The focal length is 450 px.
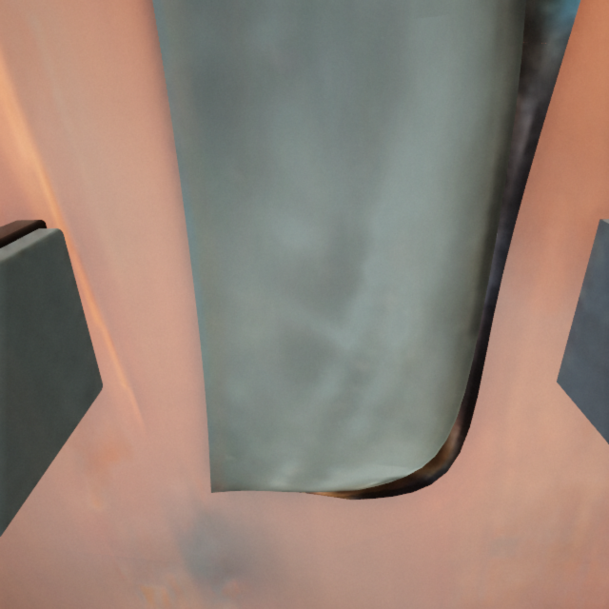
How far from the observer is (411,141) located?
62 millimetres

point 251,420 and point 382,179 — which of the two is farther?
point 251,420

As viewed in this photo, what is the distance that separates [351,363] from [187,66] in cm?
5.6

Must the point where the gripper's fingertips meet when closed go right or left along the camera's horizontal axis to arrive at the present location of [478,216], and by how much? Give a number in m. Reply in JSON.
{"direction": "right", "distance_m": 0.022}

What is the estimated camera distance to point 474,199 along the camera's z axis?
0.210 feet

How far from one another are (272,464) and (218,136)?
0.073 metres

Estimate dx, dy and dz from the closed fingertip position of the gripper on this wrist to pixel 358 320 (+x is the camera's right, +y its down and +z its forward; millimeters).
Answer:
(6, 2, 6)

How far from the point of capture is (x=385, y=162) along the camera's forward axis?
0.064m

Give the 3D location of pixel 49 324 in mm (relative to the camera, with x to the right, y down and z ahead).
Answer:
(-35, 3, 62)

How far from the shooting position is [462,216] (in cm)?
6.5

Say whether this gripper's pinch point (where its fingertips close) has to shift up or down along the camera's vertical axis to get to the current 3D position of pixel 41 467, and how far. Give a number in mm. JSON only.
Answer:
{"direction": "down", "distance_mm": 21}

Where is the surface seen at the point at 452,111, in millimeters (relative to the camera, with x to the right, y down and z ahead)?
(20, -25, 60)

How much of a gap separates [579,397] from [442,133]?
4.5 cm

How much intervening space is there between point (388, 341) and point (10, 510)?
0.189 feet

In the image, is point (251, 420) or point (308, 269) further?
point (251, 420)

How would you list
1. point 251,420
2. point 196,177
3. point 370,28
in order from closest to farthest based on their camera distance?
1. point 370,28
2. point 196,177
3. point 251,420

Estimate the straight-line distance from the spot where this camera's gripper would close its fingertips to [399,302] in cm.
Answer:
1.2

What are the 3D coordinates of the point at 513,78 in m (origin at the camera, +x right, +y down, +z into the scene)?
(0.026, -0.029, 0.057)

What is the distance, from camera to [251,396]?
0.096 meters

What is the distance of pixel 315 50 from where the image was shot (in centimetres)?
6.1

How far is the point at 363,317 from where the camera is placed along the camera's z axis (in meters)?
0.077

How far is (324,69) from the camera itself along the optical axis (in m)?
0.062

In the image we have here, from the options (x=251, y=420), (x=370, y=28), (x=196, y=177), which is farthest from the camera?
(x=251, y=420)

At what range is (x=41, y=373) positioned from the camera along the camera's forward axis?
0.060 meters

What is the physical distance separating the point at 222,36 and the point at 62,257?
0.040 meters

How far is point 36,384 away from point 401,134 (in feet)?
0.194
